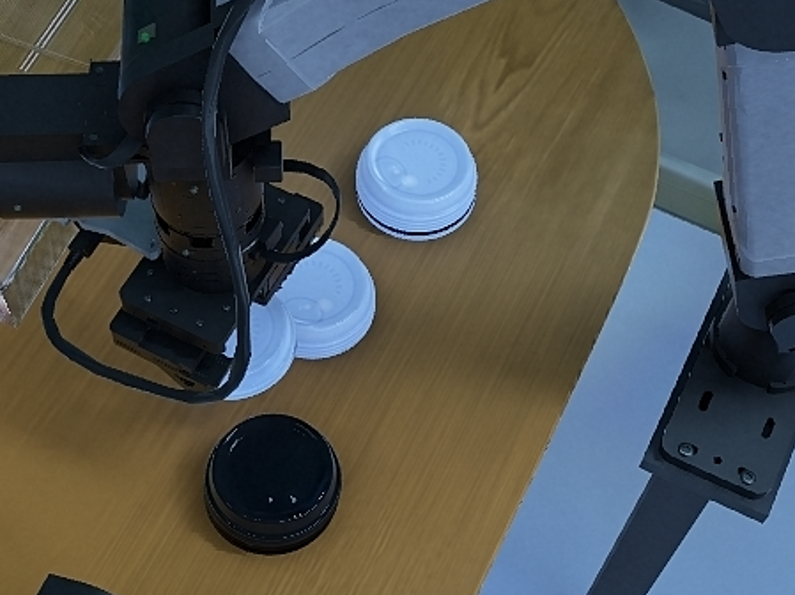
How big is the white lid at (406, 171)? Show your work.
Actual span ≈ 8.1 cm
Edge pixels: (356, 171), (476, 171)
Span in the image = 476 - 356 = 120 px
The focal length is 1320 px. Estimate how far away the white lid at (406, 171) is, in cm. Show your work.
Depth = focal length · actual span / span in the image = 1320 · 8.1 / 120 = 89.1 cm
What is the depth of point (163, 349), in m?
0.713
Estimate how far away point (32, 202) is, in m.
0.630
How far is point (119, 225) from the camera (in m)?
0.717
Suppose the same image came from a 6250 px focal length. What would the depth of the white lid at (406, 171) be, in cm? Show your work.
Depth = focal length · actual span / span in the image = 6250 · 8.1 / 120 = 421.9 cm
